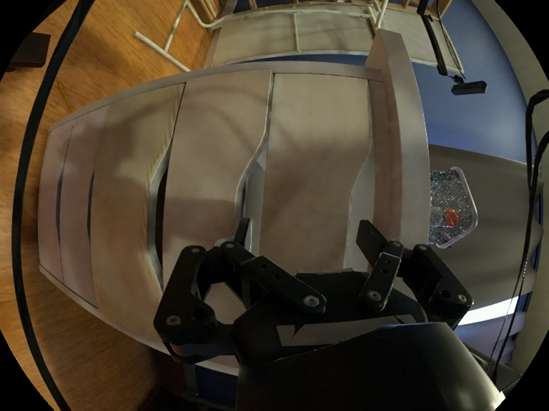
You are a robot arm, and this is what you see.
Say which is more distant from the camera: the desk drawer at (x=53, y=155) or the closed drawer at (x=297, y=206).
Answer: The desk drawer
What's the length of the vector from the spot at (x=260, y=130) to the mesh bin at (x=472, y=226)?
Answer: Around 10.8 inches
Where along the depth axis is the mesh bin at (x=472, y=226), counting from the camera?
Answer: Around 6.8 inches
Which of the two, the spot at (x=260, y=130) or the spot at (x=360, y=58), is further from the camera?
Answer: The spot at (x=360, y=58)
